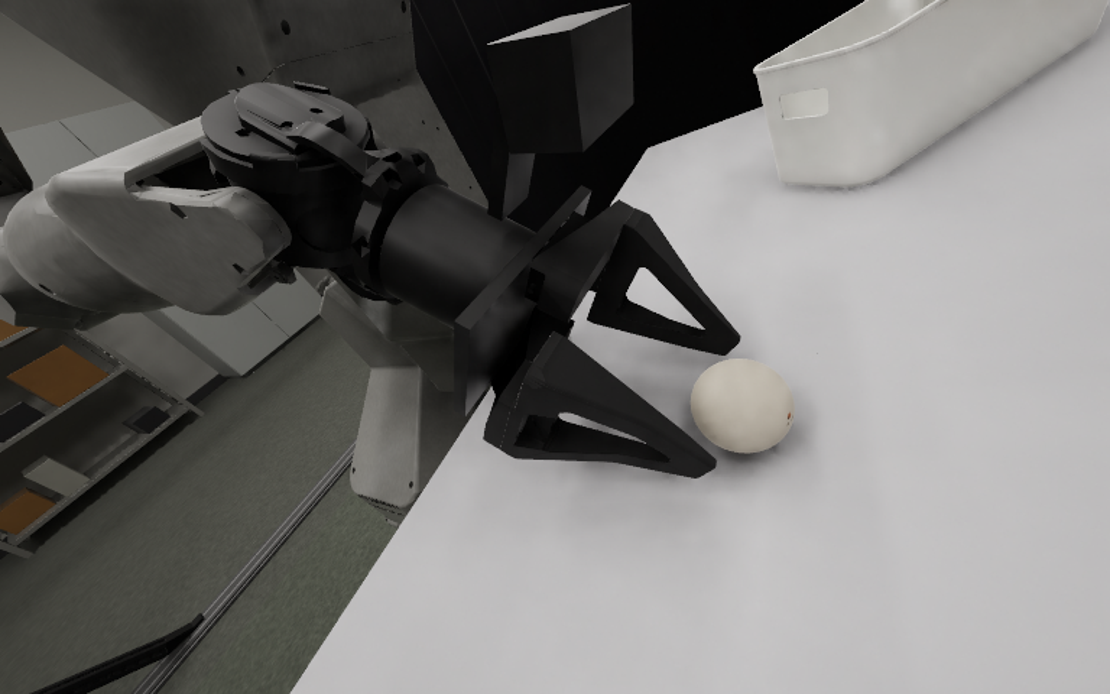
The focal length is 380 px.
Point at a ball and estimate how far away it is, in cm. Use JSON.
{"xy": [746, 392], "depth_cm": 14.5}
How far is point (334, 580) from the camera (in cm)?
103.4
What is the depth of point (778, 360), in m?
0.196
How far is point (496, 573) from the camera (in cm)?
17.4
